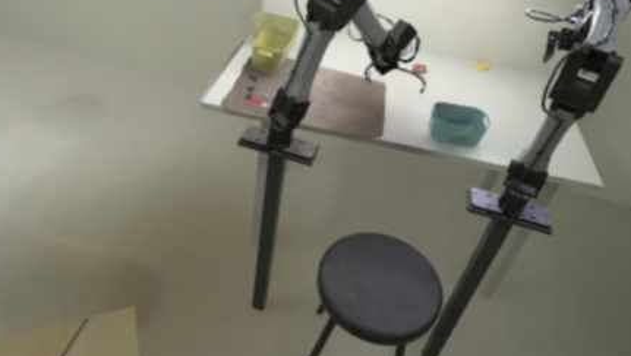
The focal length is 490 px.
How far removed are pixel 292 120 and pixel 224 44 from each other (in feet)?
5.09

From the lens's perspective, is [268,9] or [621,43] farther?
[621,43]

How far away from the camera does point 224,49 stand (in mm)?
2614

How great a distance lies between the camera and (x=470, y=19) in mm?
1806

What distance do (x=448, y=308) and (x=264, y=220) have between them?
2.061 ft

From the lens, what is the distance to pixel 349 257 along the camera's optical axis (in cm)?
143.7

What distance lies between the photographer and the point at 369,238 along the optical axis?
150.4 centimetres

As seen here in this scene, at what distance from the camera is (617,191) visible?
2537 mm

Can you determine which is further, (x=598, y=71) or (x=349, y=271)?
(x=349, y=271)

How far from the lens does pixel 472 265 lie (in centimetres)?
138.2

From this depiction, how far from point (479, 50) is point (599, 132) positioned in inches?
36.49

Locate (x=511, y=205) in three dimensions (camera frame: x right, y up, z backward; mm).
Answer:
(484, -68, -1208)

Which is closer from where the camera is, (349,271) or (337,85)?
(349,271)

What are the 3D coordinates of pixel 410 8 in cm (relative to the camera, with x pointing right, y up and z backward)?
(36.2, 64.7, -181.2)

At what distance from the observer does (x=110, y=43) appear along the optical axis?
2788mm

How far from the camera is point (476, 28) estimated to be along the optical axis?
1824 mm

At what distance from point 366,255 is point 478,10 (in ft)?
3.35
